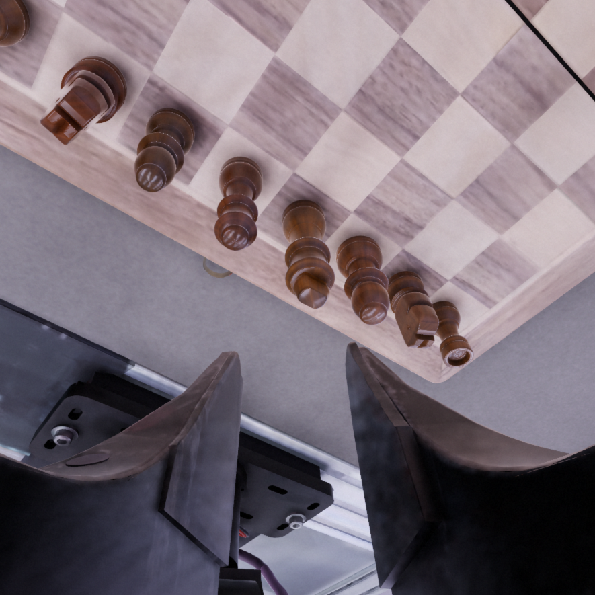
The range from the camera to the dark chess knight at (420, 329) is 20 cm.
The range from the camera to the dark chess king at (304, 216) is 19 cm.
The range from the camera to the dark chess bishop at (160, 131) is 17 cm.
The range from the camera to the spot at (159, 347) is 29 cm.
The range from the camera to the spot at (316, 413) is 33 cm.
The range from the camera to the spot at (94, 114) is 14 cm.
